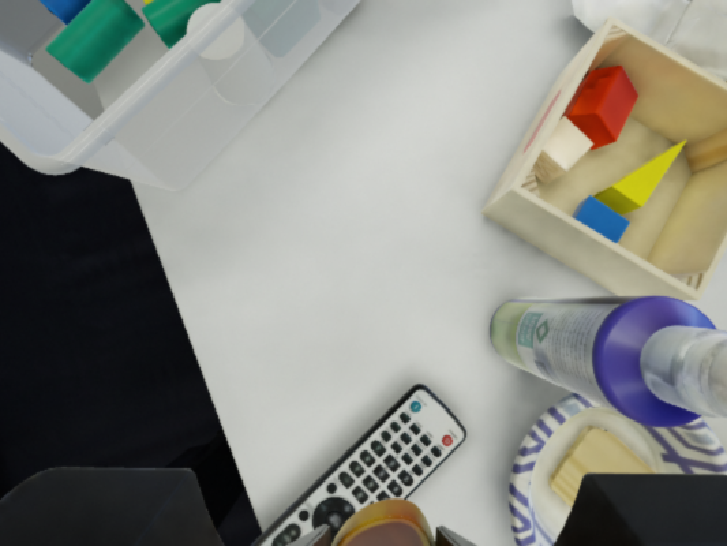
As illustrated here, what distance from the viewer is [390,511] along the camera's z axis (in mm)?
129

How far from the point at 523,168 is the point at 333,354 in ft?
0.592

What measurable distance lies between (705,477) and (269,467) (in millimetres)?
278

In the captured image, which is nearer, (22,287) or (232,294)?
(232,294)

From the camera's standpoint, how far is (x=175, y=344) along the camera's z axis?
1.025 m

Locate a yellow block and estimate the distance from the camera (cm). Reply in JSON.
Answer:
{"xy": [625, 190], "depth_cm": 24.6}

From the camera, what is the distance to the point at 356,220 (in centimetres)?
27.9

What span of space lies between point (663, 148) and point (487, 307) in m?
0.187

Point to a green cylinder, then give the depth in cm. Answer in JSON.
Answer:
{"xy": [85, 51], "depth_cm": 26.4}

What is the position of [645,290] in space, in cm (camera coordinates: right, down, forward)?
(19.0, 1.1, 23.6)

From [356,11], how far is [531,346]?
28.2 centimetres

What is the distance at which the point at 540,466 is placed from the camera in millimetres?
262

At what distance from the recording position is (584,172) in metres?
0.275

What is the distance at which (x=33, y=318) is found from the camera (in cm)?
103.7

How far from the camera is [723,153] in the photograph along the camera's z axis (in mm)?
246

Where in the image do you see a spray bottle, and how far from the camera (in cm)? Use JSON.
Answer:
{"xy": [581, 347], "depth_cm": 14.9}

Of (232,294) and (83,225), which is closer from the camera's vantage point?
(232,294)

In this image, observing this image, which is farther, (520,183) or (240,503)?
(240,503)

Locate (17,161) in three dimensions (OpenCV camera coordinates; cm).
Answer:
(-96.8, -31.1, 106.8)

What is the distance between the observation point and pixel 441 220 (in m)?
0.278
